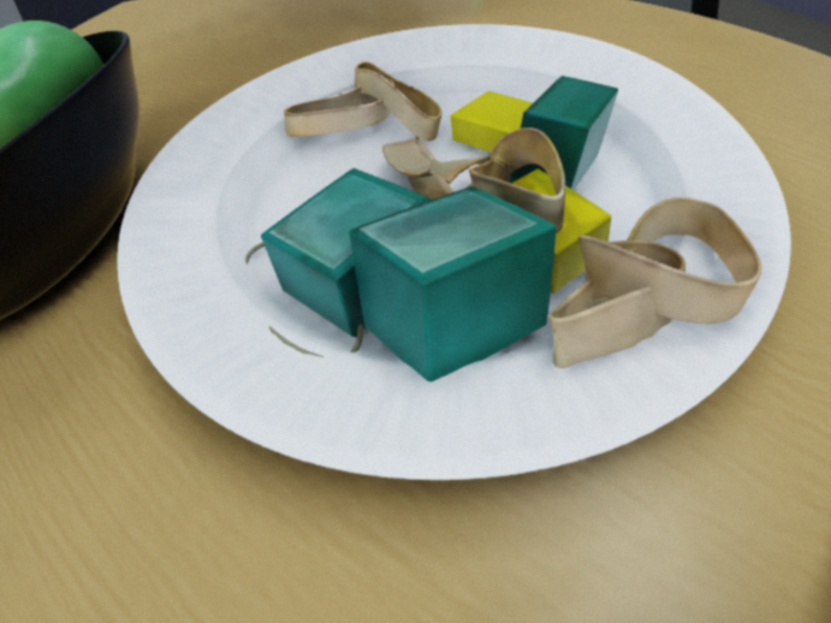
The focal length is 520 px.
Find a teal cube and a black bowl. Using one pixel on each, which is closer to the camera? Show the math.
Teal cube: at (421, 278), depth ≈ 9.7 cm
Black bowl: at (31, 239), depth ≈ 14.9 cm
Comparison: 9.7 < 14.9
Closer to the camera: teal cube
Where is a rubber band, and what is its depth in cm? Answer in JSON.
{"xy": [652, 290], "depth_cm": 10.0}
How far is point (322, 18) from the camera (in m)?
0.357
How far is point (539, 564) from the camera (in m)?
0.093
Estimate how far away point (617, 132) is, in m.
0.179
